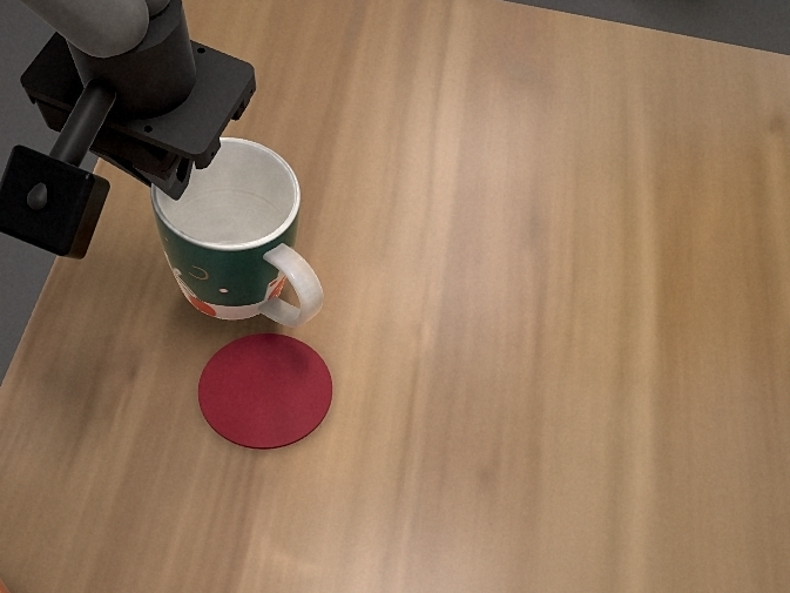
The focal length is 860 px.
**Question:** Before the grasp: does the red round coaster near (x=263, y=392) fit within a 17 cm grip aperture?
**Answer:** yes

**Question:** Who's closer to the camera, the red round coaster near (x=263, y=392) or the green white mug near (x=207, y=247)?
**Answer:** the green white mug

